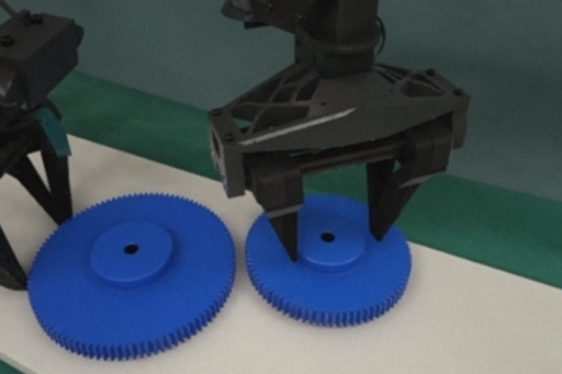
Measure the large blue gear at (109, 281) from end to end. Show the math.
Physical size ≈ 14.6 cm
Opposite edges: (28, 299), (235, 255)
Apparent size = √((235 - 28)² + (299 - 255)²) = 212 px
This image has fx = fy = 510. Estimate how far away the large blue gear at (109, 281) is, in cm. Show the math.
Depth = focal length × physical size / apparent size = 510 × 14.6 / 212 = 35.1 cm
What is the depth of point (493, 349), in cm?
31.8
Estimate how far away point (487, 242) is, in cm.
41.2
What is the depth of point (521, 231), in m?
0.420
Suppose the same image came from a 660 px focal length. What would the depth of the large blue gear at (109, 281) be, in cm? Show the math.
Depth = focal length × physical size / apparent size = 660 × 14.6 / 212 = 45.5 cm
